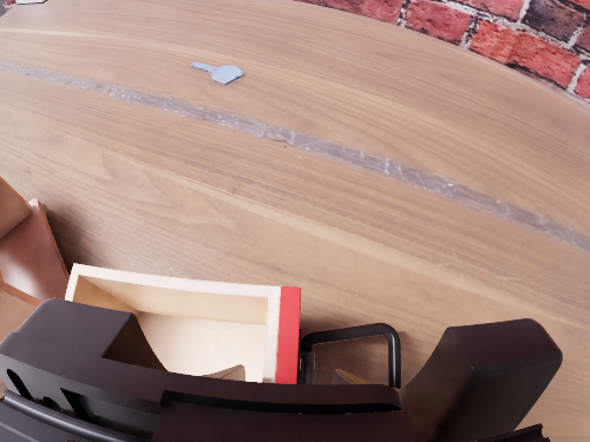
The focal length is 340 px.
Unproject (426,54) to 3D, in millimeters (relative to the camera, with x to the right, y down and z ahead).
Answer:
(172, -213, 380)

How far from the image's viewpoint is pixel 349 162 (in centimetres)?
29.7

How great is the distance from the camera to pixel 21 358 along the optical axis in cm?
3.4

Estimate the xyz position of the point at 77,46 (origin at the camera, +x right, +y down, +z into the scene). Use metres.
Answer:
(-0.330, -0.258, 0.390)

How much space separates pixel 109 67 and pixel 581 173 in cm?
60.5

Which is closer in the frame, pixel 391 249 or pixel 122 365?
pixel 122 365

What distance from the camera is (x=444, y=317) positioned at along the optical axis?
23.5 cm

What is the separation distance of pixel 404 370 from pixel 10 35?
32.62 inches

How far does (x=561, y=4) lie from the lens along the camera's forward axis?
0.880ft

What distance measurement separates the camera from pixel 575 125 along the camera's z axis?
0.34 metres

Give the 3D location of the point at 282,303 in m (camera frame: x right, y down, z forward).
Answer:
(-0.006, 0.037, 0.151)

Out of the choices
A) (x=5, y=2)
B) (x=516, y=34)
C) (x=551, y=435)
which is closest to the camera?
(x=551, y=435)

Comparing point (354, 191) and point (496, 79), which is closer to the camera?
point (354, 191)

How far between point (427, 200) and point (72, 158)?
349 mm

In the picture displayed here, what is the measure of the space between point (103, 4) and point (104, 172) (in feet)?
1.36

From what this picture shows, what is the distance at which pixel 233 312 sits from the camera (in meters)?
0.19

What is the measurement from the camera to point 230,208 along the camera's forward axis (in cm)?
27.3

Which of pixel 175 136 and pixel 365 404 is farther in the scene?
pixel 175 136

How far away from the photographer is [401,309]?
0.24 m

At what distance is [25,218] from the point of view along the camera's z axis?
0.823ft

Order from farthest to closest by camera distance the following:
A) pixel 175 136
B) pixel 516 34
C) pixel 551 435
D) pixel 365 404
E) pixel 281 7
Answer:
pixel 281 7 > pixel 516 34 > pixel 175 136 > pixel 551 435 > pixel 365 404

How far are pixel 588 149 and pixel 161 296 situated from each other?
0.50 metres

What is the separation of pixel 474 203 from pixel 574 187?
0.504 ft
